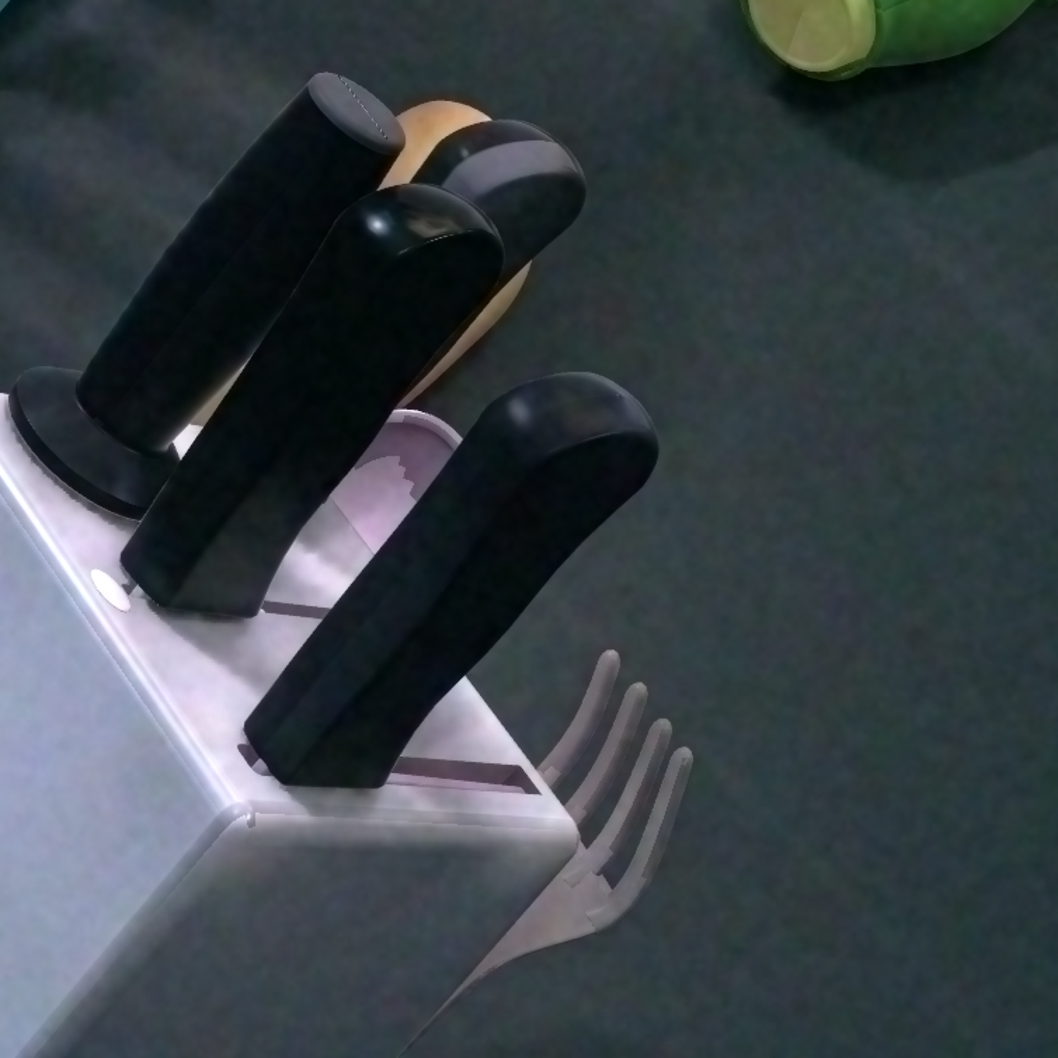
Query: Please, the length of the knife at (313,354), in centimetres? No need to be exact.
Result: 6 centimetres
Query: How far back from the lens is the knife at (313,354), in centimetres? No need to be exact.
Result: 46 centimetres
